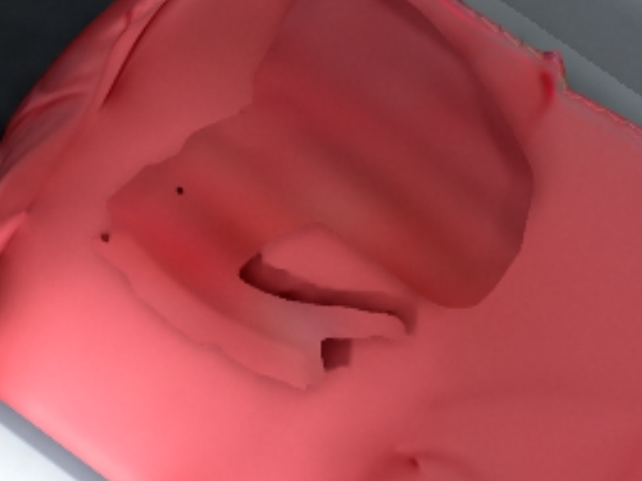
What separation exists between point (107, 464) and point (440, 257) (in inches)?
9.38

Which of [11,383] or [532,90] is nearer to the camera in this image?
[11,383]

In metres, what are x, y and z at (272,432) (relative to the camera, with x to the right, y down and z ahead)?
(-0.029, 0.119, 0.463)

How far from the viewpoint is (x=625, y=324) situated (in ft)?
1.496

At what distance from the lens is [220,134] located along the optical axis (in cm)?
46.7

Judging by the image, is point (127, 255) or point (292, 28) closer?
point (127, 255)

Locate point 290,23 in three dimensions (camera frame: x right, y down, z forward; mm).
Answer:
(-19, -142, 485)

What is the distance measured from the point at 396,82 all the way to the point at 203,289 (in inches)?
7.07

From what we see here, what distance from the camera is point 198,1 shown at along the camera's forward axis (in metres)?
0.505

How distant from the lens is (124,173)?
46.9 cm

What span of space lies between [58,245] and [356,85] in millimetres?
207

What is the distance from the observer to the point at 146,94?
1.572ft

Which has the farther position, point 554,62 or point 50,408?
point 554,62

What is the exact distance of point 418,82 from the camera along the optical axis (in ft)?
1.566

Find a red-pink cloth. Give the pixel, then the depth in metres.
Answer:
(413, 131), 0.473 metres

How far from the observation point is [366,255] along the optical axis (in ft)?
1.528

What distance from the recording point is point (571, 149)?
494 mm

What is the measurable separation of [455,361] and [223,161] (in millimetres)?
189
